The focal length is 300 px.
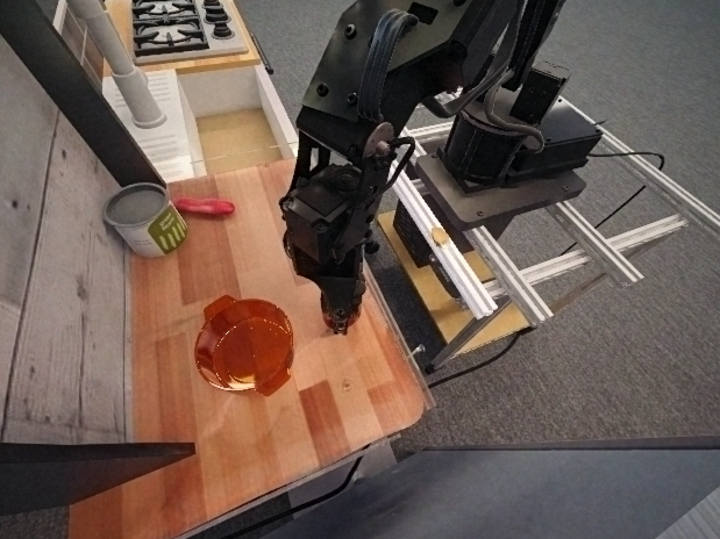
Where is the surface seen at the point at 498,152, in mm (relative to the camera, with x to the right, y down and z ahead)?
(163, -138, 362)

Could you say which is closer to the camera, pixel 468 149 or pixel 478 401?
pixel 468 149

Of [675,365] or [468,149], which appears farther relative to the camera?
[675,365]

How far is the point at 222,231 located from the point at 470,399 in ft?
2.380

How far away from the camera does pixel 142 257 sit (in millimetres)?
347

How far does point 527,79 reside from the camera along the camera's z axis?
312mm

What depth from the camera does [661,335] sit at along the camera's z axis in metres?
0.924

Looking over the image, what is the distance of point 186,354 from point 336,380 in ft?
0.485

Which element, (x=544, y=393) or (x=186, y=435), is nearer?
(x=186, y=435)

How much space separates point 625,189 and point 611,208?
6.14 inches

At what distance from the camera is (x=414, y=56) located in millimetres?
110

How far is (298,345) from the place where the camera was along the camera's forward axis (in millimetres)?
304

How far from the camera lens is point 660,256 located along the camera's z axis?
3.581 ft

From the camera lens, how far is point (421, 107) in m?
0.616

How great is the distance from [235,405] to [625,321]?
3.746 ft

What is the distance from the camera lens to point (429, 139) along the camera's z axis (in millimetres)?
560

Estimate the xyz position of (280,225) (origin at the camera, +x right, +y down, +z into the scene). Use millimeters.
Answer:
(-101, -55, 385)
